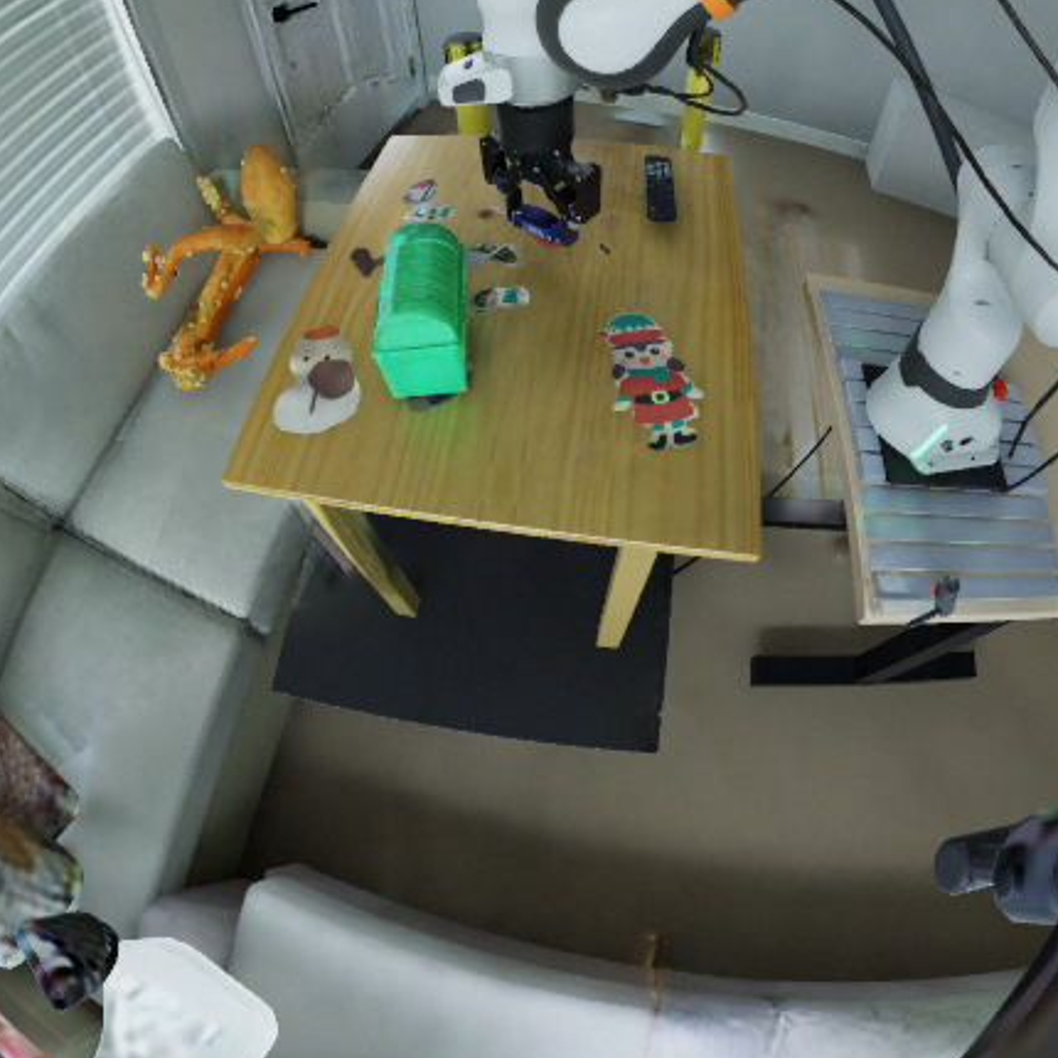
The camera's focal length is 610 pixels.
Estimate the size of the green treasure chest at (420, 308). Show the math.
Actual span: about 16.5 cm
Endpoints: (418, 395), (423, 221)
Span in pixels = sqrt((423 - 418)^2 + (395 - 221)^2) = 174 px
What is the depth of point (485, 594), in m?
1.00
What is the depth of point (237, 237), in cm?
121.7
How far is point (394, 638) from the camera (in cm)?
96.9
